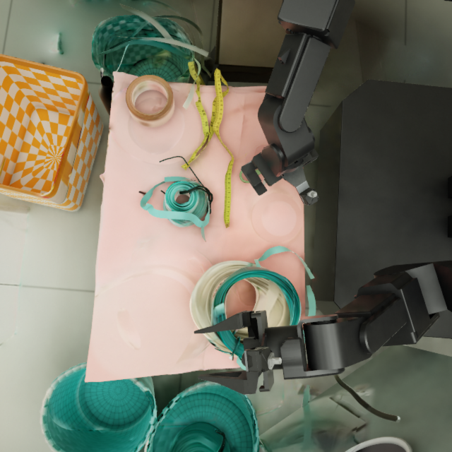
### Not the length, the width: how wide is the brown tape roll at (145, 120) in cm?
10.1

### Quick one: depth of the brown tape roll at (145, 120) in cm?
97.9

